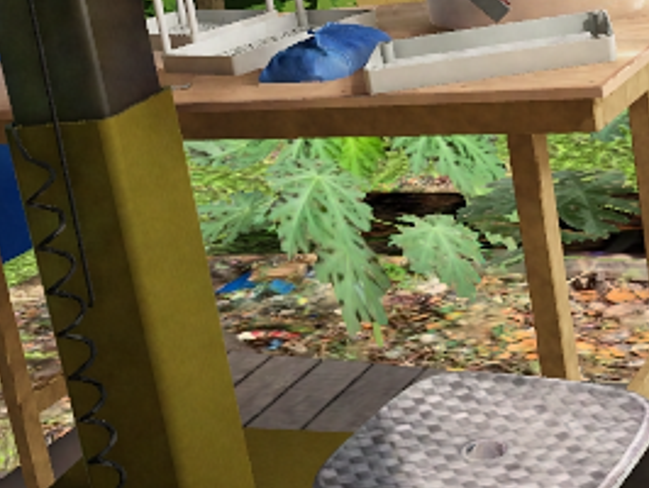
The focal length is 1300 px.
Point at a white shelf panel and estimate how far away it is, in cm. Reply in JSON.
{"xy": [520, 64], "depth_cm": 143.8}
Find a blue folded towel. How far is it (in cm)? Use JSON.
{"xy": [315, 64], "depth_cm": 160.1}
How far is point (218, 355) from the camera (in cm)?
149.6
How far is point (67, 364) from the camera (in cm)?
144.5
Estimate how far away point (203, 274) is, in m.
1.479
